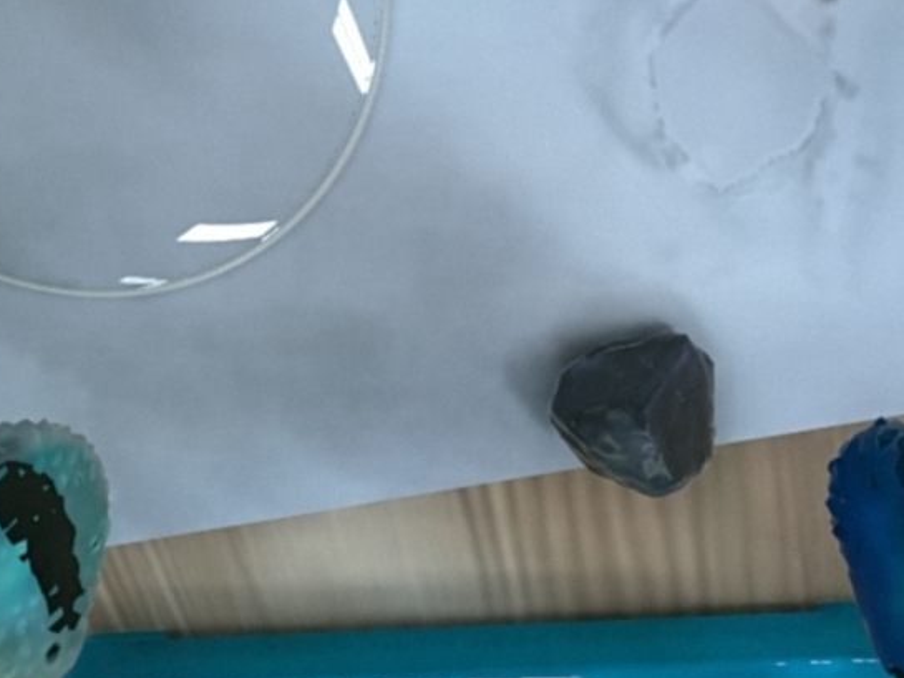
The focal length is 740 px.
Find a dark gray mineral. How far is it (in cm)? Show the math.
Position in the image: (616, 398)
Endpoints: (550, 417), (714, 413)
Apparent size = sqrt((714 - 550)**2 + (417 - 413)**2) = 164 px
Actual size ~ 2.6 cm
Distance from the camera = focal length * actual size / apparent size = 740 * 2.6 / 164 = 11.7 cm
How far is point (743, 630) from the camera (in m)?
0.14
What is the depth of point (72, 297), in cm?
12.0
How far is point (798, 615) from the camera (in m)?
0.14
